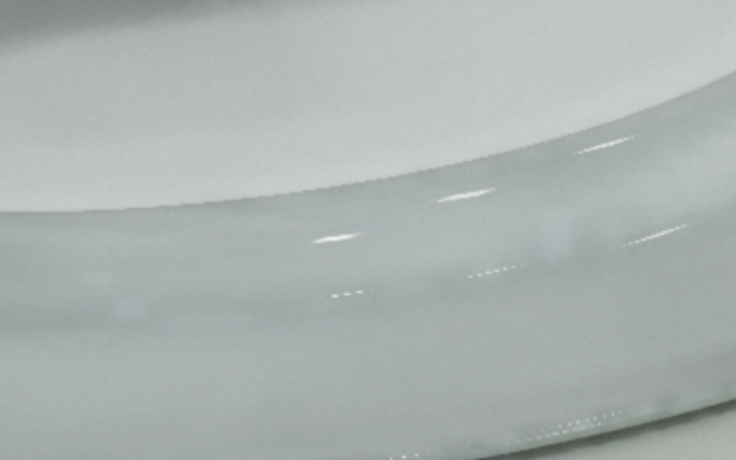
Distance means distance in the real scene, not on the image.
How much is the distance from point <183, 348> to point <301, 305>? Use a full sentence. The vector from point <183, 348> to point <301, 305> has a length of 11 mm.
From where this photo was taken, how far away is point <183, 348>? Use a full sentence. The z-distance from the camera to point <183, 348> is 466 mm.
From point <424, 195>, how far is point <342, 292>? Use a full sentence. Measured point to point, point <424, 195> and point <342, 292> are 12 mm apart.
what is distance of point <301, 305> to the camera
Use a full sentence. Point <301, 305> has a depth from the camera of 470 mm.
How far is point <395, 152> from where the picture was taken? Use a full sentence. By my estimate, point <395, 152> is 485 mm from the camera.
